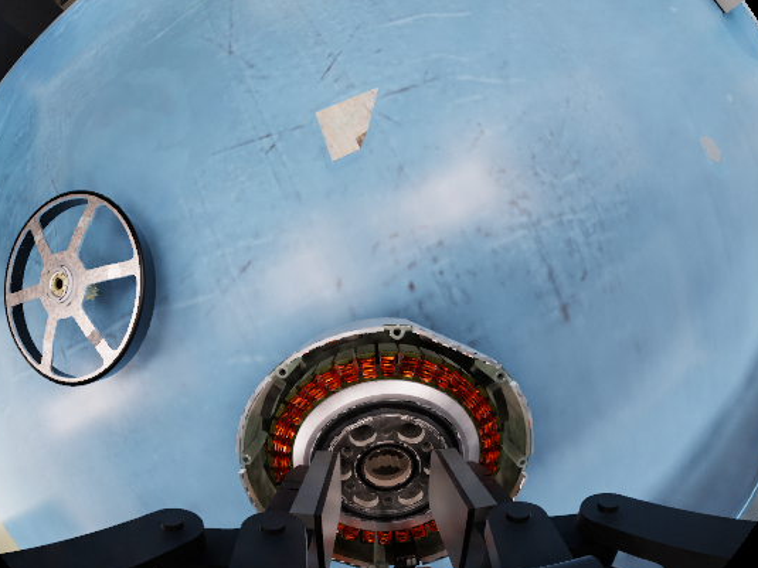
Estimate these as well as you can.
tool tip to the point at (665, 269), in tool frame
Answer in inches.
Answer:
6.2 inches right, 2.7 inches up, 1.3 inches forward
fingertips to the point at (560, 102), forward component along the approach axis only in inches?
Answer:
1.0 inches
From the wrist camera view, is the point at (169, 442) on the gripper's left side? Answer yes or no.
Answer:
Yes
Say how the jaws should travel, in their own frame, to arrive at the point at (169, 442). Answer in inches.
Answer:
4.0 inches left, 0.5 inches down, 1.6 inches forward
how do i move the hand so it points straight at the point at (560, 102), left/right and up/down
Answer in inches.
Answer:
3.6 inches right, 6.0 inches up
